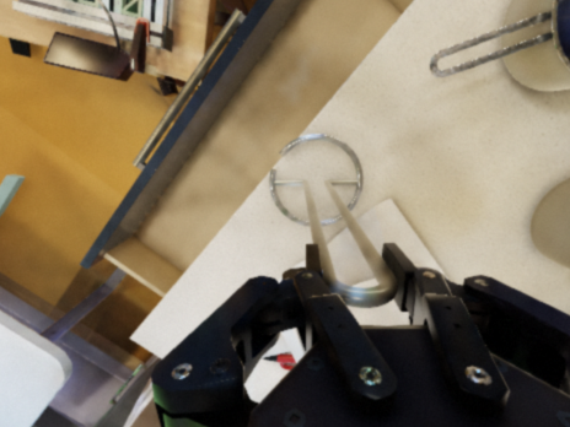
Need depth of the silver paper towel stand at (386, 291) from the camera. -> That's 124mm.
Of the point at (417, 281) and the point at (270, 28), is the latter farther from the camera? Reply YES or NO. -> YES.
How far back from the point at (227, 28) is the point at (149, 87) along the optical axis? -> 843mm, approximately.
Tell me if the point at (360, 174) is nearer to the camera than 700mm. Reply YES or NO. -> YES.
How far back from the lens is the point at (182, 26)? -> Its depth is about 563mm.
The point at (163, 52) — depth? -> The point at (163, 52) sits about 578mm away.
